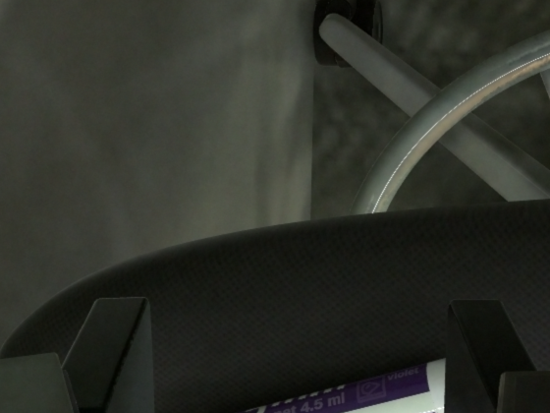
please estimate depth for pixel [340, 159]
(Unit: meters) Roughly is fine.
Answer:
1.16 meters.
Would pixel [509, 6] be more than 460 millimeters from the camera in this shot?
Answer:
Yes.
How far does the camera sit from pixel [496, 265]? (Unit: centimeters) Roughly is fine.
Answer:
37 centimeters.
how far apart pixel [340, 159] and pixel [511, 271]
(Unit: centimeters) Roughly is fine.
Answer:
80 centimeters.
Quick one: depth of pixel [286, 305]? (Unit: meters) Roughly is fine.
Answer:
0.38 meters.
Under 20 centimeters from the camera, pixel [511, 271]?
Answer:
No.
